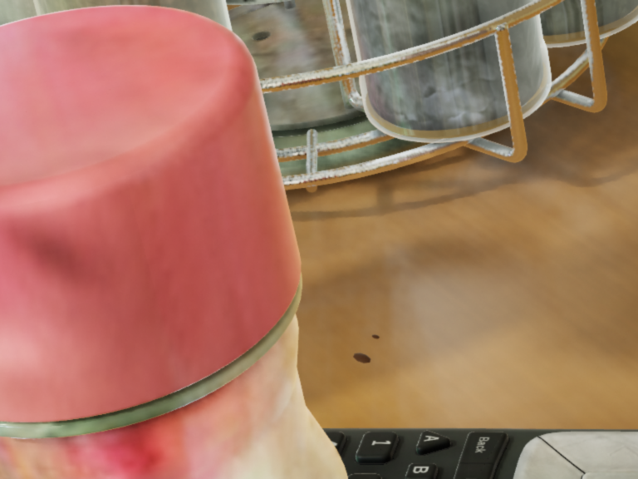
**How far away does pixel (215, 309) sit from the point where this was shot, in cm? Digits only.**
25.5

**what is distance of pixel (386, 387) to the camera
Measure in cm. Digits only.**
43.5

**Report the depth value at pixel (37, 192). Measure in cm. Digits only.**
24.1

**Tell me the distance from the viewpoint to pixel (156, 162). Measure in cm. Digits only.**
24.4

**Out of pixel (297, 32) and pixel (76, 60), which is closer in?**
pixel (76, 60)

